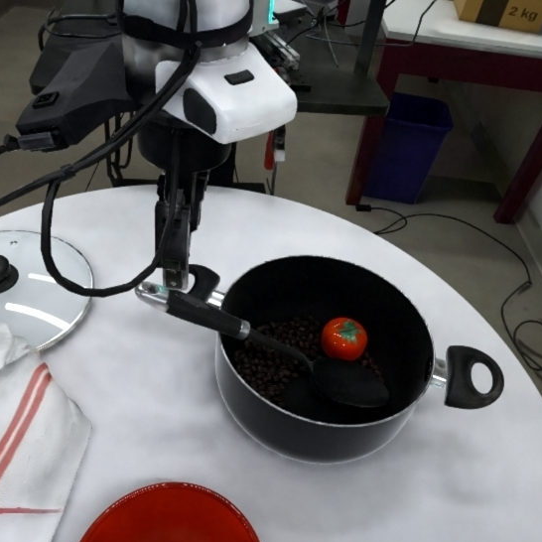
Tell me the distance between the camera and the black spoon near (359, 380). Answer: roughly 66.3 cm
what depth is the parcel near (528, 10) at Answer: roughly 187.8 cm
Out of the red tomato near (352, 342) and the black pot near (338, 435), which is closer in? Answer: the black pot
